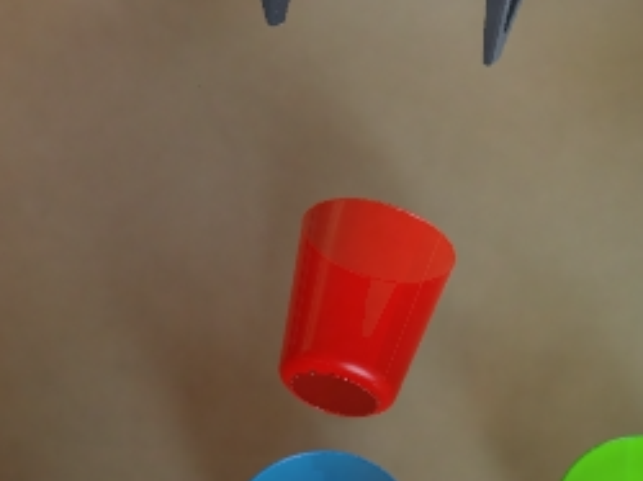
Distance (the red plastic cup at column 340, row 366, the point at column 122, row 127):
23.5cm
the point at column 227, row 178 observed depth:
93.2cm
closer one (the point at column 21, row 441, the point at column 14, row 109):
the point at column 21, row 441
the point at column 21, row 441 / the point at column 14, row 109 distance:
21.2cm
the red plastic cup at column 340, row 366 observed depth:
79.1cm
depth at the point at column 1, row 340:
87.9cm
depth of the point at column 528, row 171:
92.1cm
